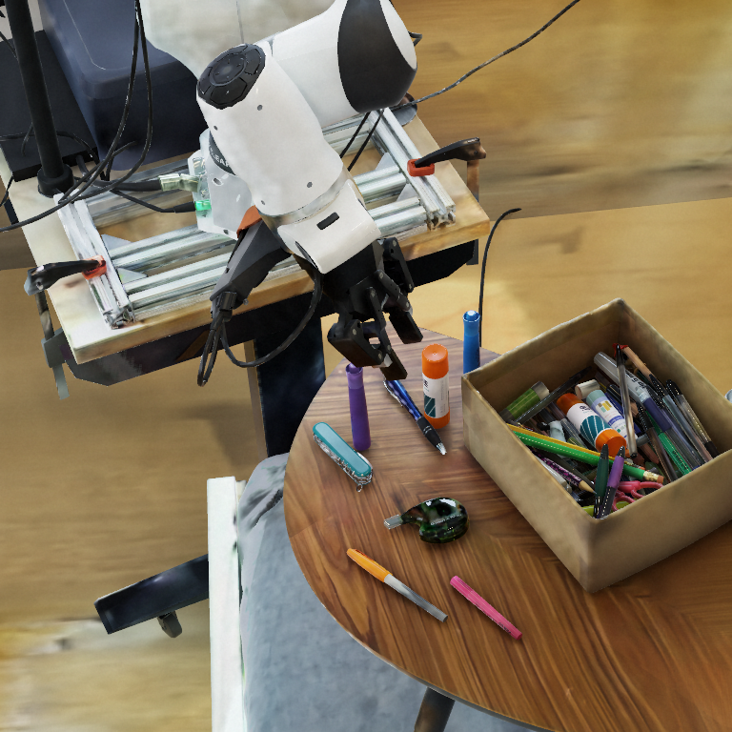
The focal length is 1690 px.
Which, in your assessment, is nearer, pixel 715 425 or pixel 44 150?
pixel 715 425

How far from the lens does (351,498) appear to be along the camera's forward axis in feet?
5.69

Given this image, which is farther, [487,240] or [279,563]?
[487,240]

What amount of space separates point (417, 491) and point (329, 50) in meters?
0.48

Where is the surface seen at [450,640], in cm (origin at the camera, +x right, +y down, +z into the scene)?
(8.0, 26.1, 160.8)

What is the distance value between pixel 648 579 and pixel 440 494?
23.0cm

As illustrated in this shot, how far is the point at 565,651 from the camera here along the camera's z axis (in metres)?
1.59

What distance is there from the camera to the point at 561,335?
1.75 m

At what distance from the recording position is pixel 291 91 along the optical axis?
4.798ft

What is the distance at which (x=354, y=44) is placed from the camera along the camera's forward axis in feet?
4.88

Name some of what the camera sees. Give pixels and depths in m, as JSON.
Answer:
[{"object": "dark green pen", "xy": [599, 484], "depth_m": 1.643}, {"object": "orange glue stick", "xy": [432, 391], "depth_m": 1.749}, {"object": "purple marker", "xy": [359, 436], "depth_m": 1.756}]

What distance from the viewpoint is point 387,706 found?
2.13 m

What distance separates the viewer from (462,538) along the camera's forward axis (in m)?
1.69

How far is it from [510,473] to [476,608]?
14.1 centimetres

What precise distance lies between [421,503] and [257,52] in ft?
1.64

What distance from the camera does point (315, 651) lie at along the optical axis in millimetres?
2188

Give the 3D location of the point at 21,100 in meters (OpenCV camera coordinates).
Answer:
(-0.519, -0.400, 2.542)

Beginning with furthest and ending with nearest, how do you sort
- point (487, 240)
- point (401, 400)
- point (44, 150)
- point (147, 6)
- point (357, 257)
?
point (487, 240)
point (44, 150)
point (147, 6)
point (401, 400)
point (357, 257)
